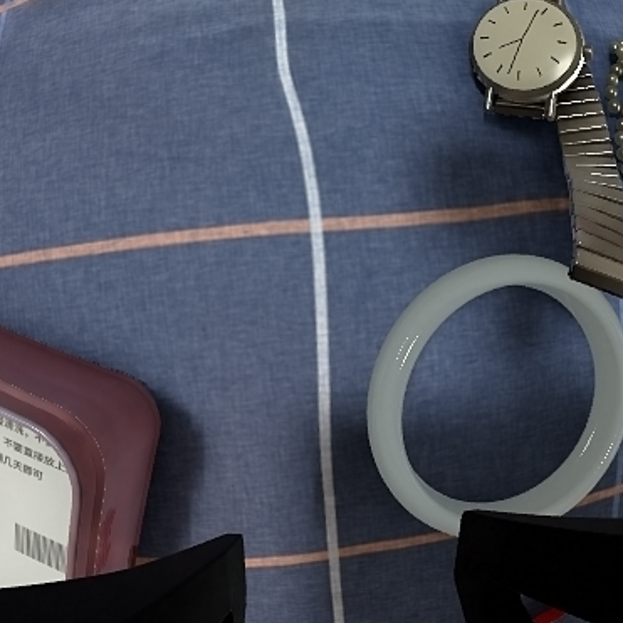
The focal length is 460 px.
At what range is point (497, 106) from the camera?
0.348 ft

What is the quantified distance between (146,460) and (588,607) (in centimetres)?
10.6

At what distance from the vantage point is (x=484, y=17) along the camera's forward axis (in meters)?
0.103

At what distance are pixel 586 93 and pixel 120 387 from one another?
0.145 meters

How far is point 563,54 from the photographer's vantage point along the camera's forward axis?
9.1cm

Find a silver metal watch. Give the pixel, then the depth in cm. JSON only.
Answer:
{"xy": [519, 32], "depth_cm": 9.6}

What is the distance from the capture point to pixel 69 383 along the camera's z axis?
3.78 inches

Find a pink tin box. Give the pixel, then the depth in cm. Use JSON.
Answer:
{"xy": [17, 370], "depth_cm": 9.1}

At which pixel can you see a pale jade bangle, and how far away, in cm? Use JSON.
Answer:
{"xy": [578, 465], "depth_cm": 10.9}

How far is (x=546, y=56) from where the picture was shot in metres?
0.093

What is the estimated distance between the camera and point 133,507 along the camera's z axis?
0.354 feet

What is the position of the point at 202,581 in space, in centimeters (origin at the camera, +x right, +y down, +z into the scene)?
(-1.1, 2.8, 4.2)

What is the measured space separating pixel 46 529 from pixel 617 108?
21.6 centimetres

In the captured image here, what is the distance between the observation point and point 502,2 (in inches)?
3.89

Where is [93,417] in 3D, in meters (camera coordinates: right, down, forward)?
(-0.044, 0.022, 0.086)

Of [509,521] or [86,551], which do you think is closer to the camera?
[509,521]

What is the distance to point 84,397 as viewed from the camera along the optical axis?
0.300 ft

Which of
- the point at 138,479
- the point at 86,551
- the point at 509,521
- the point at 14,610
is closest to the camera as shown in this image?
the point at 14,610

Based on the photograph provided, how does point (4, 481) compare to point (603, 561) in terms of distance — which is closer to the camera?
point (603, 561)

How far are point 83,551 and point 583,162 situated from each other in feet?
0.467
